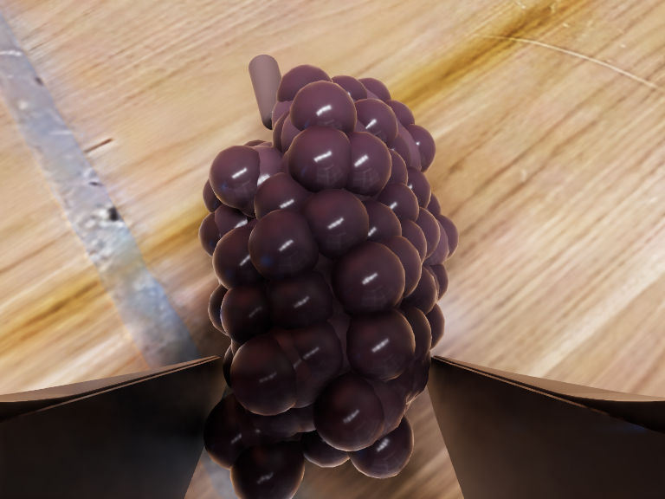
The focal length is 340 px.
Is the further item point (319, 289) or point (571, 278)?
point (571, 278)

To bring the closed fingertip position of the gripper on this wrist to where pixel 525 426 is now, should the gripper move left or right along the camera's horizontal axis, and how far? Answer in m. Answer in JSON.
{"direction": "right", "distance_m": 0.037}

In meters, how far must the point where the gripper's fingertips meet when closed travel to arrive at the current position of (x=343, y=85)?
0.096

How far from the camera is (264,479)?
0.082 m

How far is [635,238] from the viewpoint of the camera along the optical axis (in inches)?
5.88

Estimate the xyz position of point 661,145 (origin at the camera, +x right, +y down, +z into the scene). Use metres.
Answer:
(0.157, -0.050, 0.161)

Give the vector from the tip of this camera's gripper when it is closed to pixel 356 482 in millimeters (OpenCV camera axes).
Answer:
(12, 47, 12)

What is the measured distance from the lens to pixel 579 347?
138 millimetres

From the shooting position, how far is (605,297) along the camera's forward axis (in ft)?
0.469

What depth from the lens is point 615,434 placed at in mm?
41

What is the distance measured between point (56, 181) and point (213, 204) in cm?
8.9

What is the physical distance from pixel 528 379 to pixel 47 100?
21.9 cm

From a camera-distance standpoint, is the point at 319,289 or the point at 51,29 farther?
the point at 51,29

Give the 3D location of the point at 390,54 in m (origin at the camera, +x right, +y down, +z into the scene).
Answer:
(0.029, -0.098, 0.170)

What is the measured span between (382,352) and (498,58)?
16.7cm

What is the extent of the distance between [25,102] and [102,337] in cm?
12.0

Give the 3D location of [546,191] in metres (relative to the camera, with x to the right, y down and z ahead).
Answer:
(0.098, -0.026, 0.154)

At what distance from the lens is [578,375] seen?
0.135 meters

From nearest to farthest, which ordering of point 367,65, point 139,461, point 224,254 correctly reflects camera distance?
point 139,461 < point 224,254 < point 367,65

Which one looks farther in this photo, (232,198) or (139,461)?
(232,198)

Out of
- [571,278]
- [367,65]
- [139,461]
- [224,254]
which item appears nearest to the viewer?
[139,461]

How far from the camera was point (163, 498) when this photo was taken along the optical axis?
0.075 metres

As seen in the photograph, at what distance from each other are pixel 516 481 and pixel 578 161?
0.496 ft

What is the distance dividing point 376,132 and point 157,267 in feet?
0.344

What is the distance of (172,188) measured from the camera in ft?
0.494

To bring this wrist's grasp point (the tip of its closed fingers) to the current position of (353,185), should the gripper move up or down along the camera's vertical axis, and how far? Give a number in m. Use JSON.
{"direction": "up", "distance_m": 0.057}

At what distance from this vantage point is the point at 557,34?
17.5cm
